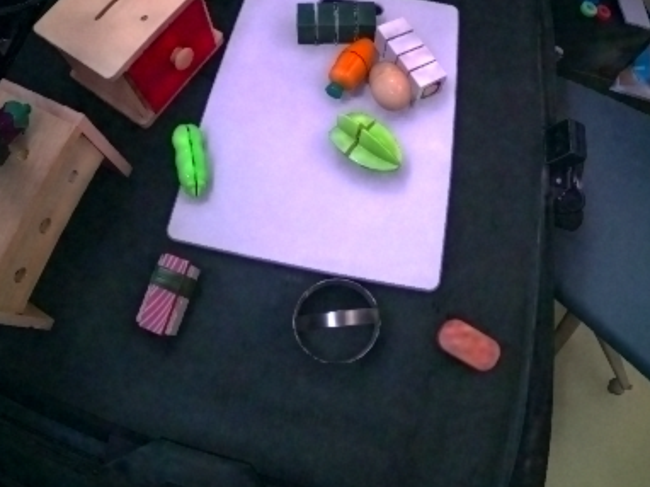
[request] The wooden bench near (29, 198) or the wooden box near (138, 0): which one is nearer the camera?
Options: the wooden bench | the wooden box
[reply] the wooden bench
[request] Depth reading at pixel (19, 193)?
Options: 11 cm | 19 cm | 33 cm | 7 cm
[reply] 33 cm
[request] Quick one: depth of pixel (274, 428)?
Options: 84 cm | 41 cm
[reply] 41 cm
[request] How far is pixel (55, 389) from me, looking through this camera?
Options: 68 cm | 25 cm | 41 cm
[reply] 41 cm
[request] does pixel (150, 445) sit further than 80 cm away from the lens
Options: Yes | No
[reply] No
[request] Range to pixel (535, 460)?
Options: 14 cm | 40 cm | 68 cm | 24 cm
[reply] 40 cm
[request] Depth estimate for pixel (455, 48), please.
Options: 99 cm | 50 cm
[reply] 50 cm
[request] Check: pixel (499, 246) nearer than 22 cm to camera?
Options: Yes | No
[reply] No
